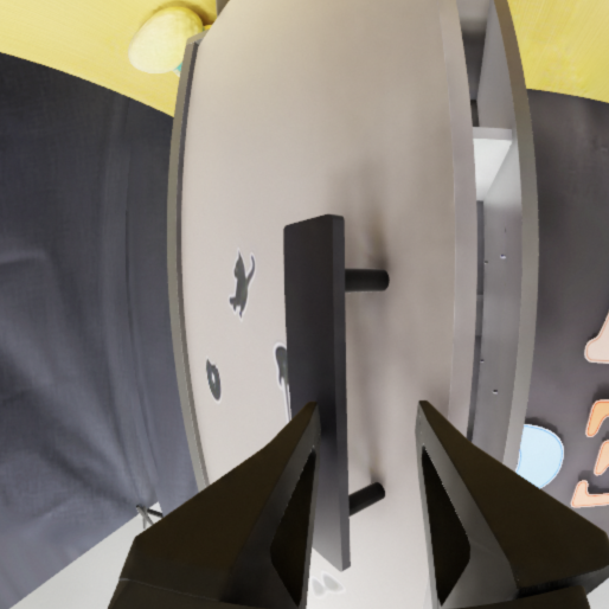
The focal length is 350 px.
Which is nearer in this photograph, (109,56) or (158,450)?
(109,56)

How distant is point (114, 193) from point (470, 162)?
119.0cm

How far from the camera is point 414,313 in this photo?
0.121 m

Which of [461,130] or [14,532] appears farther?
[14,532]

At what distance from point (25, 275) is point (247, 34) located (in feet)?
3.209

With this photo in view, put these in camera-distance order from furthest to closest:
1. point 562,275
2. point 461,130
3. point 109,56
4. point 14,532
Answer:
point 14,532 → point 562,275 → point 109,56 → point 461,130

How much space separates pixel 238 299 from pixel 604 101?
3.014 feet

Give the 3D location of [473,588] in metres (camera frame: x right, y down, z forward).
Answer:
(0.029, 0.050, 0.042)

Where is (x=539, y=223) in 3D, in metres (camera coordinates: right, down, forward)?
(0.488, -0.195, 0.621)

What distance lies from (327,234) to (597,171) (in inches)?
32.64

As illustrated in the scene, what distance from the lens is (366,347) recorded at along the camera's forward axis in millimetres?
144

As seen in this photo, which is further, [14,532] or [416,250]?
[14,532]

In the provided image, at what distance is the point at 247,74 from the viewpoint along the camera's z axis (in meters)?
0.240

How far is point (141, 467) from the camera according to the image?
1074 millimetres

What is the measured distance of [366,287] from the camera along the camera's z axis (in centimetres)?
12.6

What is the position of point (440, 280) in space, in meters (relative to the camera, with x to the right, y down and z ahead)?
(0.045, -0.009, 0.111)

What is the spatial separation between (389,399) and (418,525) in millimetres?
57

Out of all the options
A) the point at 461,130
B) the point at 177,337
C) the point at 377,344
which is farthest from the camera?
the point at 177,337

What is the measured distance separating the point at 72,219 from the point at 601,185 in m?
1.465

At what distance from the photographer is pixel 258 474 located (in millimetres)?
64

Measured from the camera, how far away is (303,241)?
11.6 centimetres

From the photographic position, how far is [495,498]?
4.7cm

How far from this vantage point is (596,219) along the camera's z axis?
571 millimetres
